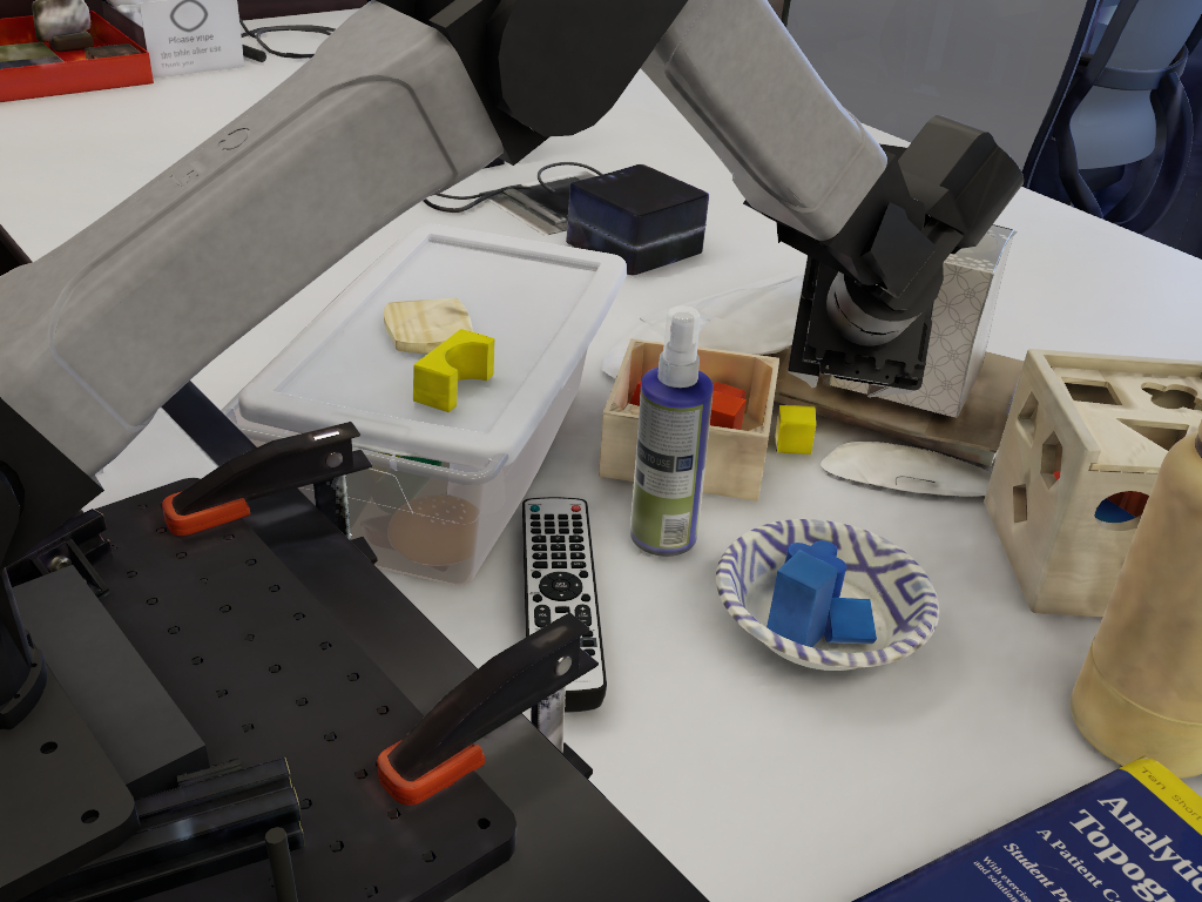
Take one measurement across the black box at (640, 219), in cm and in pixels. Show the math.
True span: about 15.7 cm
Edges: (568, 214), (706, 225)
Apparent span = sqrt((706 - 568)^2 + (225 - 214)^2) = 138 px
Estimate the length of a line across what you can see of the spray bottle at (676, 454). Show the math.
True span: about 5.0 cm
Edges: (636, 451), (706, 457)
Apparent span = sqrt((706 - 636)^2 + (457 - 451)^2) = 70 px
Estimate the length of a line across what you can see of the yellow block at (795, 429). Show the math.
True span: about 4.1 cm
Edges: (795, 405), (795, 453)
Apparent span = 453 - 405 = 48 px
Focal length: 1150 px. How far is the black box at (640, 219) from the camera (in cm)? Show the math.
Distance from the camera = focal length * true span / apparent span = 1150 * 15.7 / 138 = 130.8 cm
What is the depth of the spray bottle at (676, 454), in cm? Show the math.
Distance from the camera = focal length * true span / apparent span = 1150 * 5.0 / 70 = 82.1 cm
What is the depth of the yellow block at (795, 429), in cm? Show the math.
Distance from the camera = focal length * true span / apparent span = 1150 * 4.1 / 48 = 98.2 cm
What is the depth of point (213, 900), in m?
0.42
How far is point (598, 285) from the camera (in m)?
0.96
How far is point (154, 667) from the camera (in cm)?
51.6
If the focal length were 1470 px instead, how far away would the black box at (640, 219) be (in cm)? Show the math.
Distance from the camera = focal length * true span / apparent span = 1470 * 15.7 / 138 = 167.2 cm
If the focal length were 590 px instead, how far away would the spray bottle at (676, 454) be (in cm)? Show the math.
Distance from the camera = focal length * true span / apparent span = 590 * 5.0 / 70 = 42.1 cm
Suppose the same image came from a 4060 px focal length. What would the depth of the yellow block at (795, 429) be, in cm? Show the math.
Distance from the camera = focal length * true span / apparent span = 4060 * 4.1 / 48 = 346.8 cm
